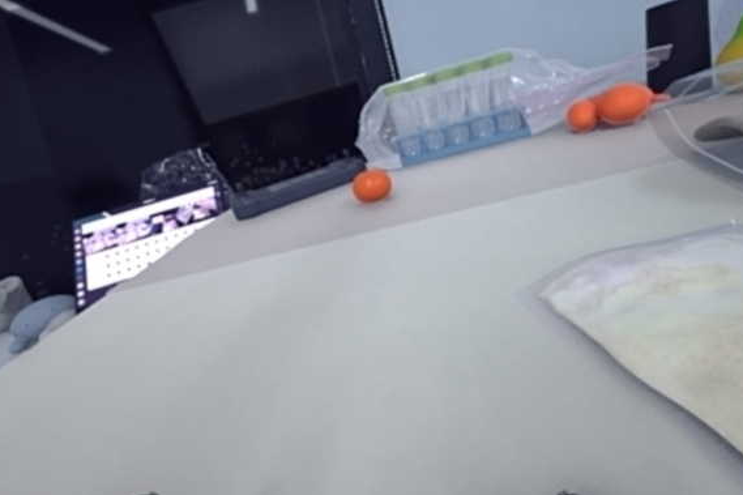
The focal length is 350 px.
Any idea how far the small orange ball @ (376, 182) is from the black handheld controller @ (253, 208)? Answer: about 7.9 inches
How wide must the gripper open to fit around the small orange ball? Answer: about 1.7 inches
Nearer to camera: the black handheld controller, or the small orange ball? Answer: the small orange ball
